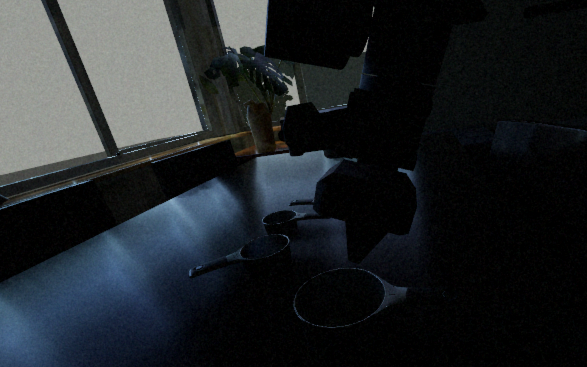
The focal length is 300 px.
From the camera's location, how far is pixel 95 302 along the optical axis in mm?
462

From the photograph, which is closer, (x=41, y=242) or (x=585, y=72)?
(x=41, y=242)

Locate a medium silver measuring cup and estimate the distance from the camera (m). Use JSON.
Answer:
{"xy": [268, 258], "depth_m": 0.404}

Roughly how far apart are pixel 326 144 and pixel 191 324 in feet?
0.883

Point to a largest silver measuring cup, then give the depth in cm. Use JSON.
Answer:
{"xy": [329, 299], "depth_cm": 31.7}

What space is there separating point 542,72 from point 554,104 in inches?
7.13

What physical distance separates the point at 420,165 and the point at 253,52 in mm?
1507

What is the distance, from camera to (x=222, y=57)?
1.790 metres

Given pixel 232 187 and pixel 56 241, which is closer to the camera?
pixel 56 241

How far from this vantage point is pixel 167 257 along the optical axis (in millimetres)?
565

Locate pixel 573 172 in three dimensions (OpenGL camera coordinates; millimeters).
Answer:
(407, 16, -399)

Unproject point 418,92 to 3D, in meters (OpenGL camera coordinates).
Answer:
(0.089, 0.064, -0.209)

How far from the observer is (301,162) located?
1181 mm

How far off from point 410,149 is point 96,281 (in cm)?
55.2

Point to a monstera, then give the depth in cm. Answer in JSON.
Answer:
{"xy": [258, 110], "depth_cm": 159.3}

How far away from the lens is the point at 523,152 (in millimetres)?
540

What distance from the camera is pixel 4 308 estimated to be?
0.512 metres

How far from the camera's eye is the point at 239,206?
0.781 metres

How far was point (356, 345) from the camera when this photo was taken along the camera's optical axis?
238mm

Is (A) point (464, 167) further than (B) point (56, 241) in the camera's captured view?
No
